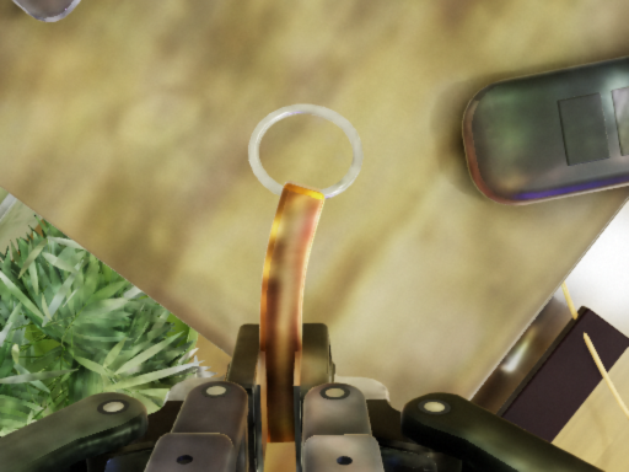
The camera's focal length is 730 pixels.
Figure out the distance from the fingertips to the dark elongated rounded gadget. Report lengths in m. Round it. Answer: approximately 0.10 m
